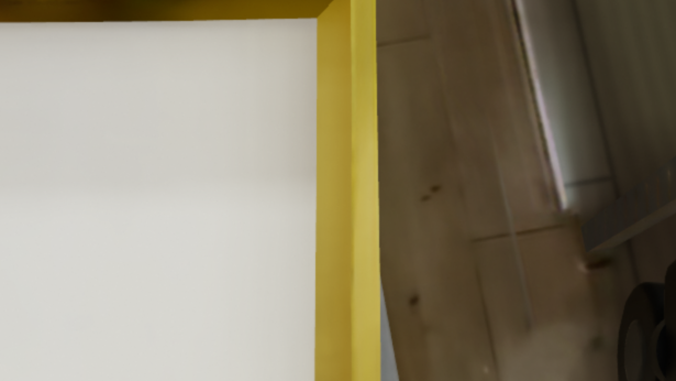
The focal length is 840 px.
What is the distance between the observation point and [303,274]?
0.30 m

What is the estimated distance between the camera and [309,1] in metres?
0.32

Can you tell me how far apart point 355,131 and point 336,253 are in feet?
0.21

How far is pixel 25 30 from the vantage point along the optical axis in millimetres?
326

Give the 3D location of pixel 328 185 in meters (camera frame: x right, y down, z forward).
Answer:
(-0.003, -0.002, 0.306)

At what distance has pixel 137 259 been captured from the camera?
11.99 inches

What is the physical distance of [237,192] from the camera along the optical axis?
30.8cm

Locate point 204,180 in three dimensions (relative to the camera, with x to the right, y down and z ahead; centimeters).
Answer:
(-4.8, -0.4, 31.0)

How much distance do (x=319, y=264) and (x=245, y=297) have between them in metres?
0.03

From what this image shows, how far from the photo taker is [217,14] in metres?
0.32

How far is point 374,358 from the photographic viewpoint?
0.24m

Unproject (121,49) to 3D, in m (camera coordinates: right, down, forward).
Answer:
(-0.080, -0.052, 0.323)

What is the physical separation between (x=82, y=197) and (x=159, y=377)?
7.1cm

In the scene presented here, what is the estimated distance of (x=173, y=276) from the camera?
11.92 inches

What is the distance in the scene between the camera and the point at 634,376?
95.4 cm
